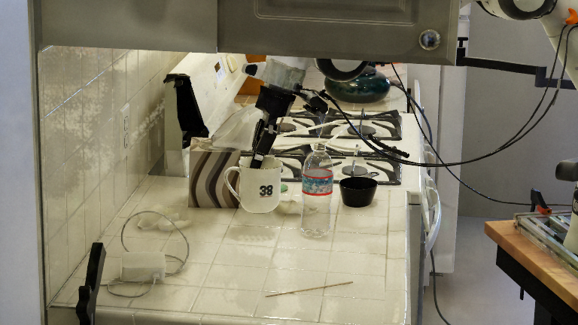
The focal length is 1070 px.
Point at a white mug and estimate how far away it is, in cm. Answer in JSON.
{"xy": [256, 189], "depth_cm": 214.0}
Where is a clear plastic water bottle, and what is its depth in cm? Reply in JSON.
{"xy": [323, 171], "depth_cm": 216.0}
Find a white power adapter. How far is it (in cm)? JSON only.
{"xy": [141, 270], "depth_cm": 194.5}
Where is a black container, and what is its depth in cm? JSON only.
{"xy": [355, 189], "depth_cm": 237.0}
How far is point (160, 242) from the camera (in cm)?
215.4
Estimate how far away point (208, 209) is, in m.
2.354
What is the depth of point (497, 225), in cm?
263.0
